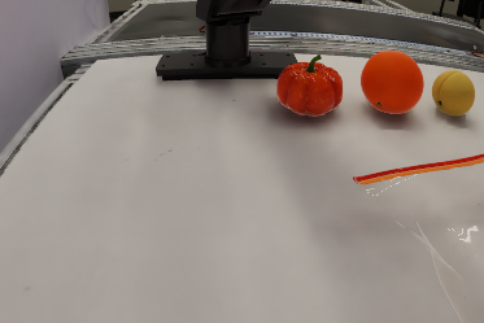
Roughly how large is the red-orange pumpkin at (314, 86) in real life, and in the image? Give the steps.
Actual span: about 7.3 cm
Endpoints: (279, 99), (341, 77)
Span in pixels = sqrt((341 - 279)^2 + (99 - 77)^2) = 66 px
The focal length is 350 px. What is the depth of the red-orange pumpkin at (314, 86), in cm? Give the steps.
Distance from the camera = focal length * actual span / span in pixels = 350 * 7.3 / 66 = 38.7 cm
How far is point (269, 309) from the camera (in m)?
0.198
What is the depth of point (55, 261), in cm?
20.8
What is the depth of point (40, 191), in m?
0.262
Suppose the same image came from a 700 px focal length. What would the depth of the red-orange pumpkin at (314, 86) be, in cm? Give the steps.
Distance from the camera = focal length * actual span / span in pixels = 700 * 7.3 / 66 = 77.4 cm
